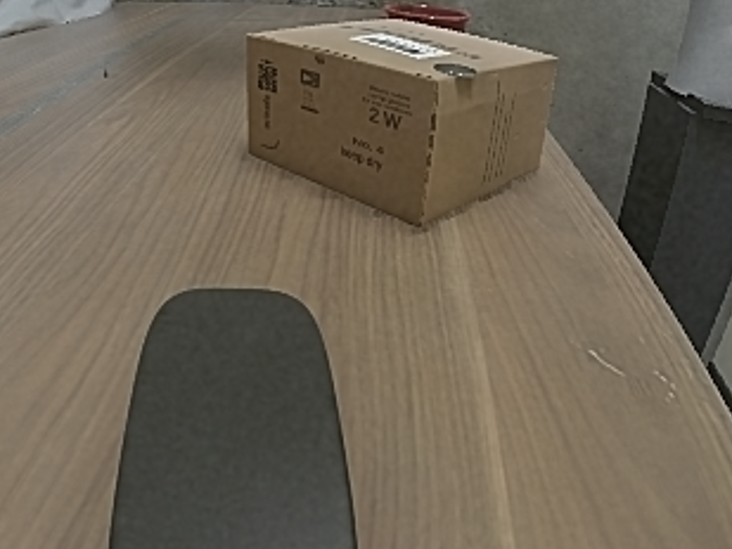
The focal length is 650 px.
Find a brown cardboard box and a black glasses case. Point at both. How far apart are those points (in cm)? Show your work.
Brown cardboard box: pixel (361, 126), depth ≈ 36.4 cm
Black glasses case: pixel (278, 509), depth ≈ 14.9 cm
Gap across the image ≈ 14.0 cm
Depth gap = 36.4 - 14.9 = 21.5 cm
Straight-line distance = √(gap across the image² + depth gap²) = √(14.0² + 21.5²) = 25.7 cm
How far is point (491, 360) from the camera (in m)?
0.254
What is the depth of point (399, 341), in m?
0.266
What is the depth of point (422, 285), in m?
0.306
